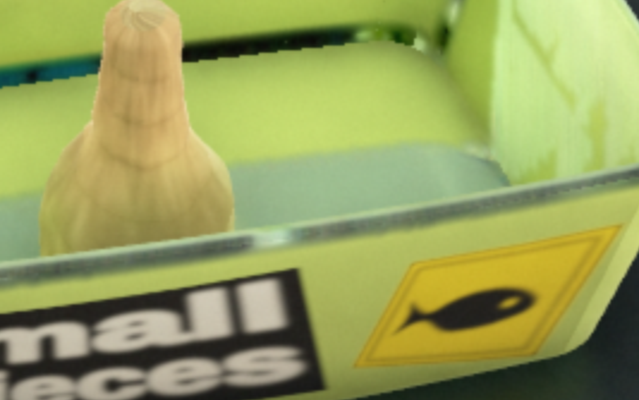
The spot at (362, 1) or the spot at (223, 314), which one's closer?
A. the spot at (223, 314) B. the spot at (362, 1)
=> A
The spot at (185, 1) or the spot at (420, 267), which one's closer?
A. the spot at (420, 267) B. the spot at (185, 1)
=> A
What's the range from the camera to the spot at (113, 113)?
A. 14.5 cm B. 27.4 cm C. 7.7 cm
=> B
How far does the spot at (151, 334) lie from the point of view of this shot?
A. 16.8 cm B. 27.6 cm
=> B
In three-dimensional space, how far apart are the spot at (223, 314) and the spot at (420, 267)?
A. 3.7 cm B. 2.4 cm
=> B
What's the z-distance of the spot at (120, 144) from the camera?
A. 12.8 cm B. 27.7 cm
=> B
